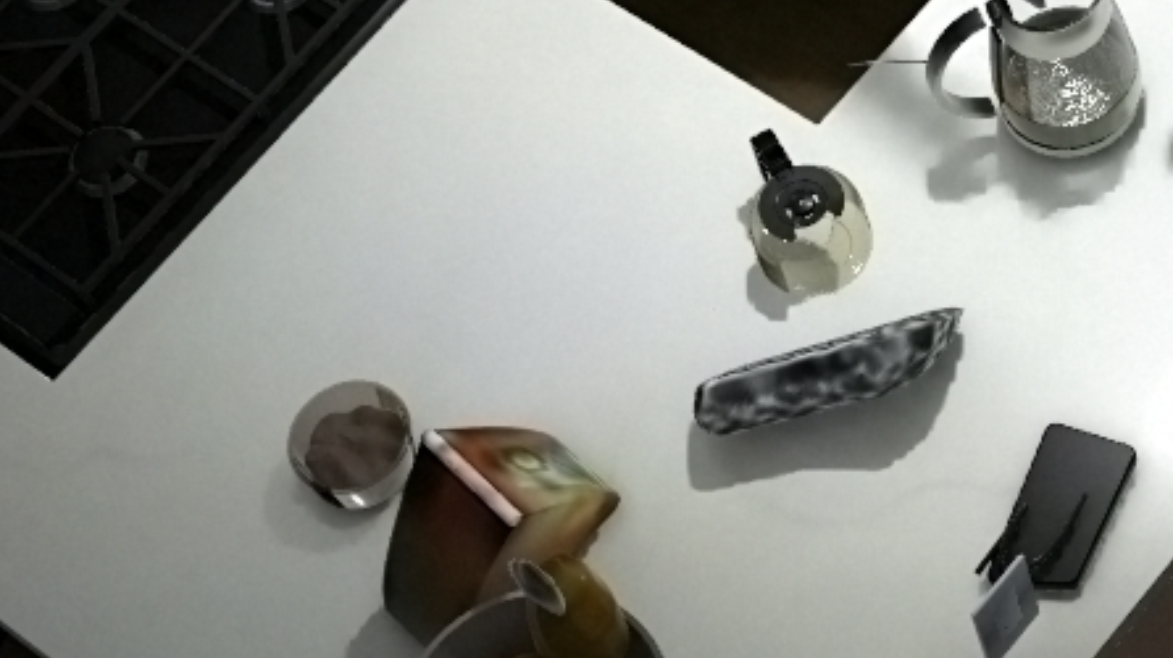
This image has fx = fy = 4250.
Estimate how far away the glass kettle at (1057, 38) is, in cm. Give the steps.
Actual size ≈ 15.0 cm
Endpoints: (989, 44), (1128, 32)
Apparent size = √((1128 − 989)² + (44 − 32)²) = 140 px
Distance = focal length × actual size ÷ apparent size = 4250 × 15.0 ÷ 140 = 455.4 cm
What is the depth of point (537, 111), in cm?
475.2
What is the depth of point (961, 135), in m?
4.646
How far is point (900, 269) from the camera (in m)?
4.556
